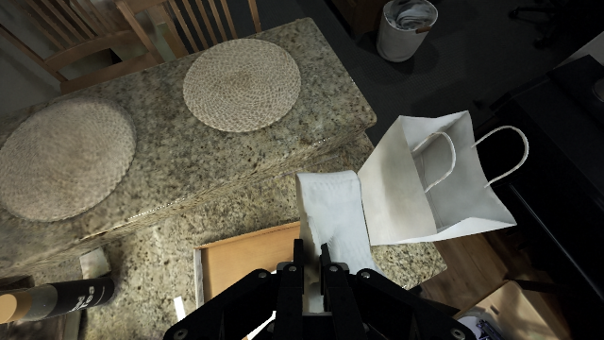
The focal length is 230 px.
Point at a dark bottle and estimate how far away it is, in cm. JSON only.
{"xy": [95, 290], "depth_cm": 58.6}
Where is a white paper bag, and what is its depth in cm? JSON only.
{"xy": [427, 178], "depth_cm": 60.6}
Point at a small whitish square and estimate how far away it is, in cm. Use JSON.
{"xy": [93, 261], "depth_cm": 66.0}
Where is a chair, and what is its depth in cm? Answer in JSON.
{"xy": [139, 7], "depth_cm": 79.9}
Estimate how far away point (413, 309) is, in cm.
10.9
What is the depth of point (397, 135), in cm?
46.1
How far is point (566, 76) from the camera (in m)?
0.99
